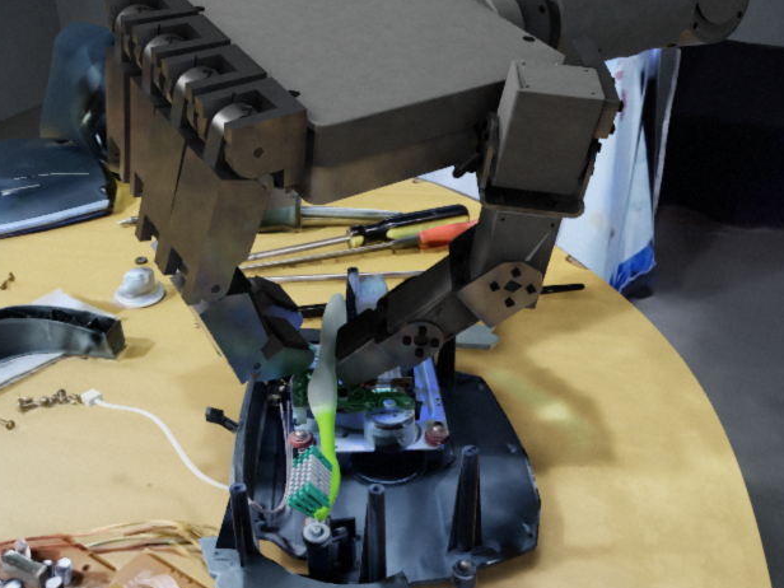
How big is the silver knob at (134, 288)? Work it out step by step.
Physical span ~ 3.0 cm
Edge pixels: (114, 299), (155, 278)
Span in pixels = sqrt((155 - 114)**2 + (299 - 278)**2) = 46 px
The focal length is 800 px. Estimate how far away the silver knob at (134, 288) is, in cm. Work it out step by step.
Distance from the camera = focal length * physical span / span in pixels = 800 * 3.0 / 46 = 52.2 cm
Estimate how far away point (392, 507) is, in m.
0.350
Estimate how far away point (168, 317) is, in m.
0.518
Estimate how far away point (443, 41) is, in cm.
32.3
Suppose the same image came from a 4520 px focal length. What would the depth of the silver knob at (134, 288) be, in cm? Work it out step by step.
Distance from the camera = focal length * physical span / span in pixels = 4520 * 3.0 / 46 = 294.8 cm
